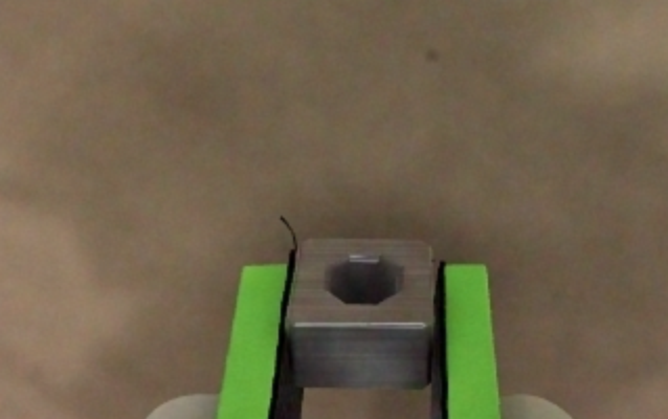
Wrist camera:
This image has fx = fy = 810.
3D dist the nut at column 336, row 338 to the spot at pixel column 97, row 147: 6.6 centimetres.
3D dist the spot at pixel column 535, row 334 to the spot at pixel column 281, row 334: 7.7 centimetres.
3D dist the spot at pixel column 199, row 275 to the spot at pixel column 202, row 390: 3.5 centimetres.
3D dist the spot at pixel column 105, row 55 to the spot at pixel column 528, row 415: 9.4 centimetres.
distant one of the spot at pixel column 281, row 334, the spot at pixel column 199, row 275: The spot at pixel column 199, row 275.
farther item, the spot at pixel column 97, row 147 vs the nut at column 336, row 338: The spot at pixel column 97, row 147.
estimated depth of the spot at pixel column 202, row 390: 19.3 centimetres.
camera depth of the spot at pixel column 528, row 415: 11.1 centimetres.
